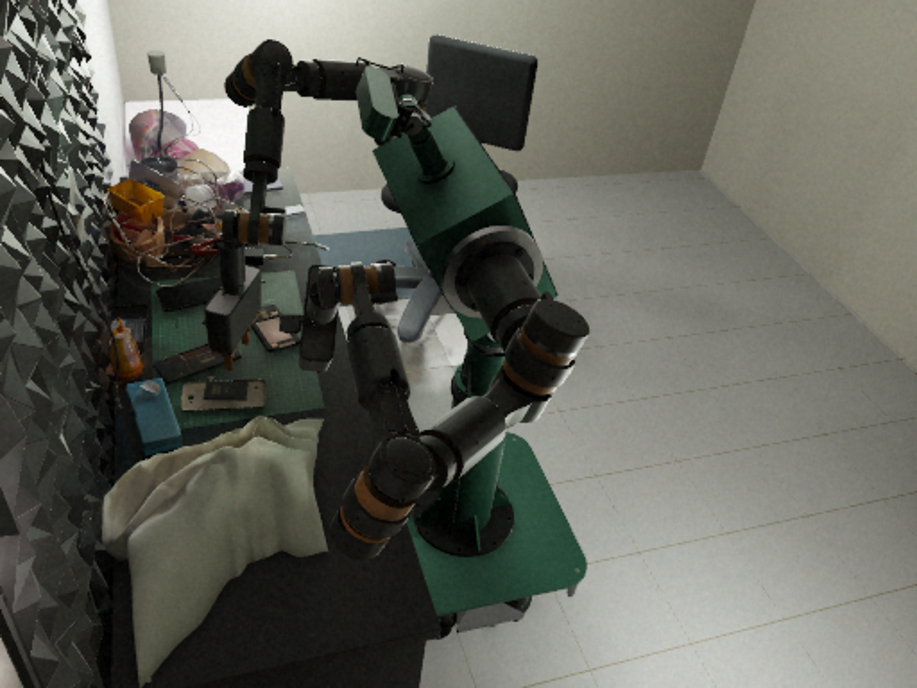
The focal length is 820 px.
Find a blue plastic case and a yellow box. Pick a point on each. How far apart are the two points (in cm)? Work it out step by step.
Blue plastic case: pixel (158, 405), depth ~ 141.6 cm
Yellow box: pixel (144, 208), depth ~ 178.4 cm
Gap in the image plane ~ 43.5 cm
Depth gap = 178.4 - 141.6 = 36.8 cm
Distance = sqrt(gap in the image plane**2 + depth gap**2) = sqrt(43.5**2 + 36.8**2) = 57.0 cm
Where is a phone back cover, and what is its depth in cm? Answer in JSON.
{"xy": [197, 391], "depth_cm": 149.0}
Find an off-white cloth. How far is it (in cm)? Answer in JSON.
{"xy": [222, 529], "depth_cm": 119.1}
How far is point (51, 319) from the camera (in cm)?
99.9
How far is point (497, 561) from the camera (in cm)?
191.2
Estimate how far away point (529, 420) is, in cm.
116.3
